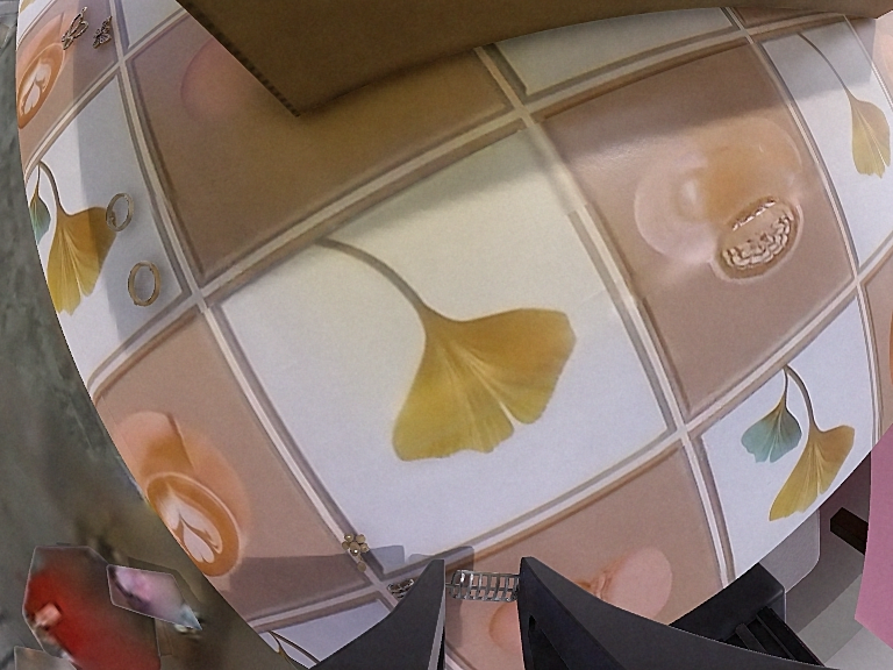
Estimate the gripper-frame move that brings the fingertips to the gold hoop earring at 154,270.

Left: 10 cm, up: 7 cm, forward: 2 cm

